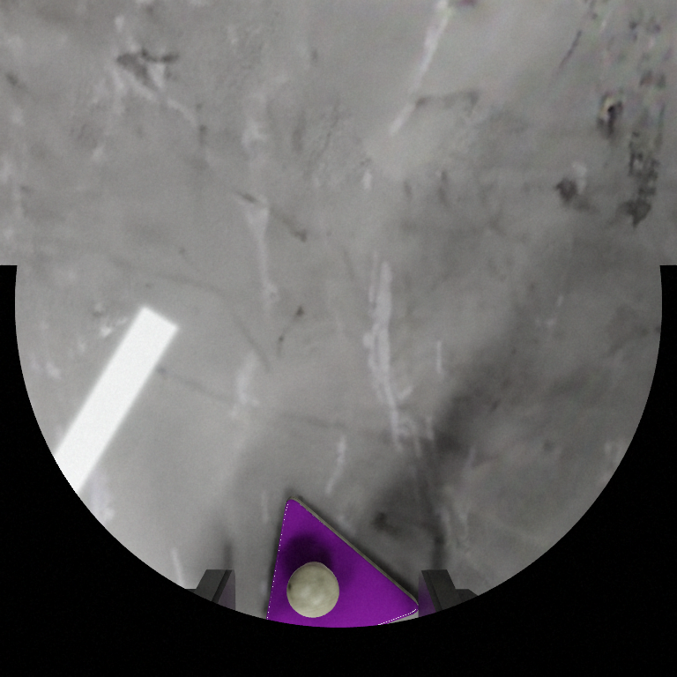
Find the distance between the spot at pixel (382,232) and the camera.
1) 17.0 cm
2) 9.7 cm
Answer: 1)
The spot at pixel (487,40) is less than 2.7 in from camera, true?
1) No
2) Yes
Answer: 1)
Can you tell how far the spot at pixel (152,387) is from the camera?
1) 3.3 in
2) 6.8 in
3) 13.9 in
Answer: 2)
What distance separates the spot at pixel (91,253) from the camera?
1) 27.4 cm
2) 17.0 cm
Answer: 2)
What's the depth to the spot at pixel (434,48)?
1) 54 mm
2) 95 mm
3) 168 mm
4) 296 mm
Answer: 3)
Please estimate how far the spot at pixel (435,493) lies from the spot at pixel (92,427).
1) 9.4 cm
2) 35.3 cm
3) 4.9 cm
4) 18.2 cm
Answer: 1)
